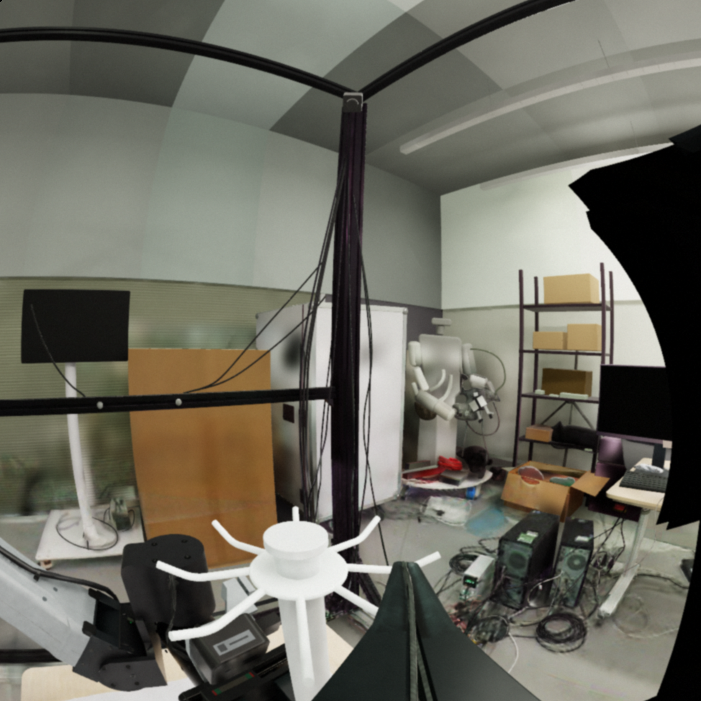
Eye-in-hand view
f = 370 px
(1) Judging from the image, how far is the white hook stand at <296, 562> from the spot at pixel <355, 276>? Report lengths in millimetres. Format: JSON
Solution: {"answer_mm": 1288}
(2) Judging from the image, how far is the spot at pixel <250, 511> from the spot at pixel <676, 437>? Report lengths in millimetres. Format: JSON
Solution: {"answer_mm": 2002}
(3) Judging from the image, how far is the spot at pixel <530, 682> from the spot at pixel <176, 585>? Report lengths in millimetres. Format: JSON
Solution: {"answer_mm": 1347}
(4) Judging from the image, how far is the spot at pixel <357, 542> from the spot at pixel <676, 623>? Report lengths in millimetres. Format: JSON
Solution: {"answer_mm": 1847}
(5) From the camera, how far is the white hook stand at <296, 562>? Report lengths in millimetres. Format: JSON
Solution: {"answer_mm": 115}
